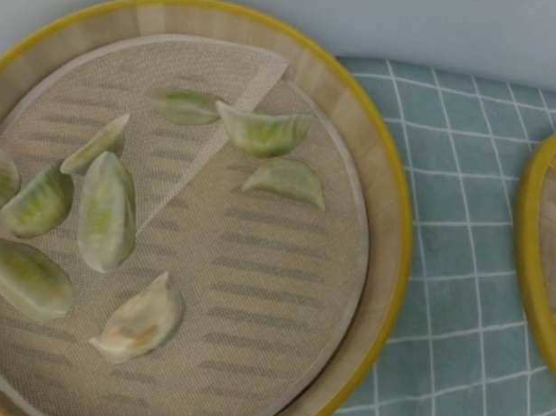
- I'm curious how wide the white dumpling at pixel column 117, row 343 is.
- 3.0 cm
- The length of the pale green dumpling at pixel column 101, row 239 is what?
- 6.0 cm
